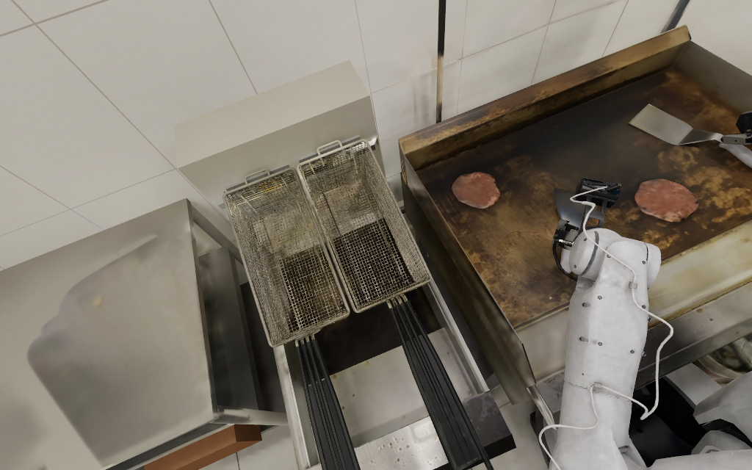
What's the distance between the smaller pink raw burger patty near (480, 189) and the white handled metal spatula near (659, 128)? 537 mm
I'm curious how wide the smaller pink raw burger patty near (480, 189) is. 117 mm
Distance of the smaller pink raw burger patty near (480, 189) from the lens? 919 mm
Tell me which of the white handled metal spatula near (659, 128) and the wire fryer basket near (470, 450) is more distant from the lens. the white handled metal spatula
